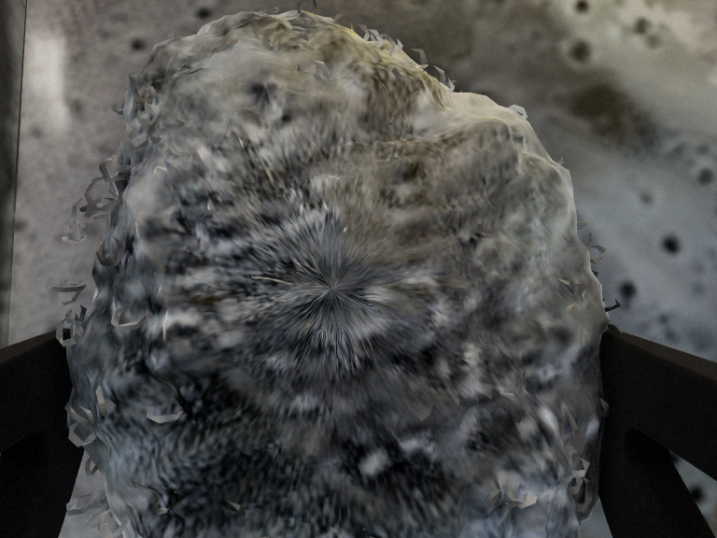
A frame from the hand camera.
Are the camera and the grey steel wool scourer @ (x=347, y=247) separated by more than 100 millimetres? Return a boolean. False
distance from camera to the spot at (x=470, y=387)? 67 millimetres or so.
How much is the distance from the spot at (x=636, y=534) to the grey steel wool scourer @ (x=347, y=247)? Just about 49 millimetres.
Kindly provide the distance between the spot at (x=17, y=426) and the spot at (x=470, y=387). Roughly 52 millimetres in a straight line.
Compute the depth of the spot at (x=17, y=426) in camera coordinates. The camera is 63 millimetres from the spot at (x=17, y=426).
